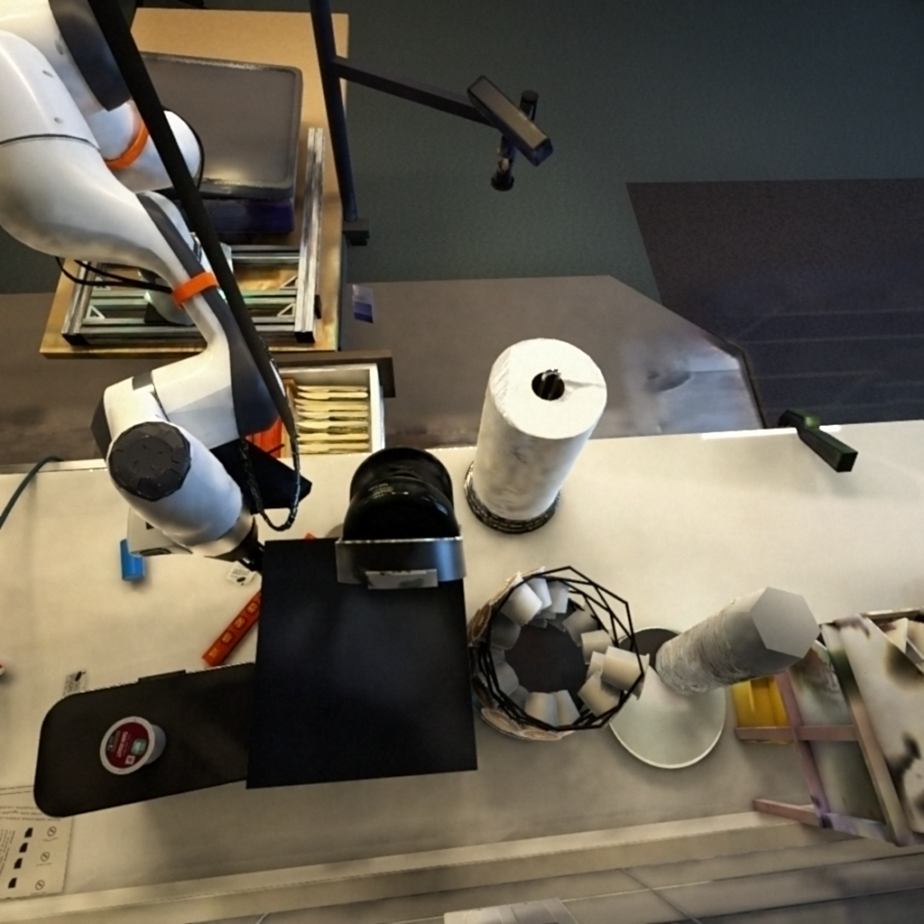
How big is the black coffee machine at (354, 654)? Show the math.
True size ~ 23.8 cm
Opposite edges: (347, 511), (361, 779)
Apparent size = sqrt((361 - 347)**2 + (779 - 511)**2) = 268 px
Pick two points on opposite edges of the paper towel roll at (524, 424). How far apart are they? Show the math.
True size ~ 13.9 cm
Opposite edges: (484, 403), (579, 454)
Apparent size = sqrt((579 - 484)**2 + (454 - 403)**2) = 108 px
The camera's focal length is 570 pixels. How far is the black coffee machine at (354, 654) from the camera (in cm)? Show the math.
Distance = focal length * true size / apparent size = 570 * 23.8 / 268 = 50.6 cm
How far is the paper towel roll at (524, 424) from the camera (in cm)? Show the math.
Distance = focal length * true size / apparent size = 570 * 13.9 / 108 = 73.4 cm
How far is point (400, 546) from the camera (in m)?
0.471
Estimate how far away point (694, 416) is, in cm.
209.1
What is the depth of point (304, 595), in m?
0.567
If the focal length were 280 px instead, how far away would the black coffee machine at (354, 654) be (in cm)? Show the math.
Distance = focal length * true size / apparent size = 280 * 23.8 / 268 = 24.9 cm
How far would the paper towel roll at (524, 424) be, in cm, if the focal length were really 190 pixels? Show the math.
Distance = focal length * true size / apparent size = 190 * 13.9 / 108 = 24.5 cm
